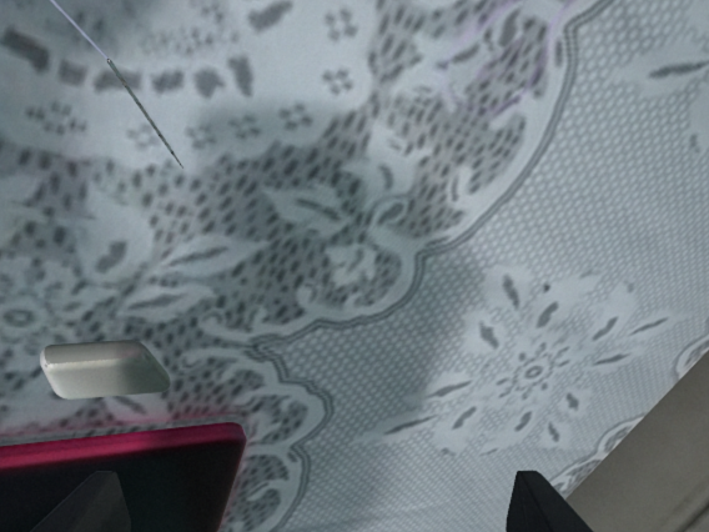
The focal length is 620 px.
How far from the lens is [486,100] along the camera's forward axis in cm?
21.5

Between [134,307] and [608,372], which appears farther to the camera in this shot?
[608,372]

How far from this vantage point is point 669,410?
443 millimetres

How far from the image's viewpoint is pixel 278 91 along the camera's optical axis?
0.183m

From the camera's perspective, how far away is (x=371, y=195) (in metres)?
0.221

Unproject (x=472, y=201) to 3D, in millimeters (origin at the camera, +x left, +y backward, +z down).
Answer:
(-46, -242, -25)

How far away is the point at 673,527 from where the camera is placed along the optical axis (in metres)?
0.434

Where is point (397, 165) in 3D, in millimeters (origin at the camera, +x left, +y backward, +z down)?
(-15, -217, -35)

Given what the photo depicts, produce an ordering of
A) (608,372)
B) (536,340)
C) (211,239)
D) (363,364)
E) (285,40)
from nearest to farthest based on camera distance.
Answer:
1. (285,40)
2. (211,239)
3. (363,364)
4. (536,340)
5. (608,372)

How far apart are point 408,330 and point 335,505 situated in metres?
0.129

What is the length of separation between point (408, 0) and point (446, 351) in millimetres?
168

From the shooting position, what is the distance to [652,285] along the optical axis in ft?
1.092

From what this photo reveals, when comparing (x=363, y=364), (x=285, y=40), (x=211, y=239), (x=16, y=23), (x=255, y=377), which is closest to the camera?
(x=16, y=23)

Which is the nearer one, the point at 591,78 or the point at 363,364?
the point at 591,78

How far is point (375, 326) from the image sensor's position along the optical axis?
0.265 metres

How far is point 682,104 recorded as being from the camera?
0.837 ft

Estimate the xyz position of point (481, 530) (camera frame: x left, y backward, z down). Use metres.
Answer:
(-0.090, -0.446, 0.187)

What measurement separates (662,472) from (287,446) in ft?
0.960

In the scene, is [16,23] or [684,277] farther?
[684,277]

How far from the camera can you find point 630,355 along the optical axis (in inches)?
14.65

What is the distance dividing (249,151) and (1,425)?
0.436 feet

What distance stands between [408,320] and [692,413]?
27.2cm

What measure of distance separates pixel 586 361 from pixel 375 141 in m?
0.216
